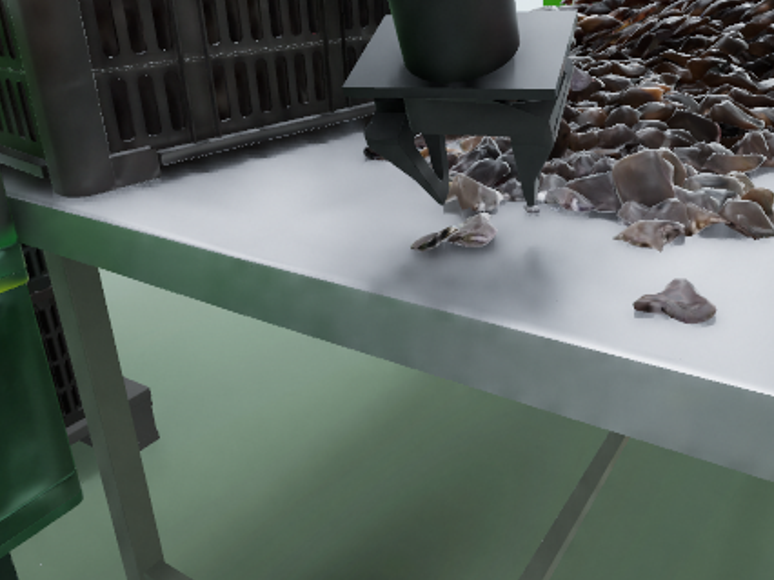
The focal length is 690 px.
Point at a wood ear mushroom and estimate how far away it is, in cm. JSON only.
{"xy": [471, 233], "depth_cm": 39.8}
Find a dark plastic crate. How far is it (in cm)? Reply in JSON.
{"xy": [84, 110], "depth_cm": 49.5}
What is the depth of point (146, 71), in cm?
53.4
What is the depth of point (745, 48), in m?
0.685
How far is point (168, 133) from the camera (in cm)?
55.8
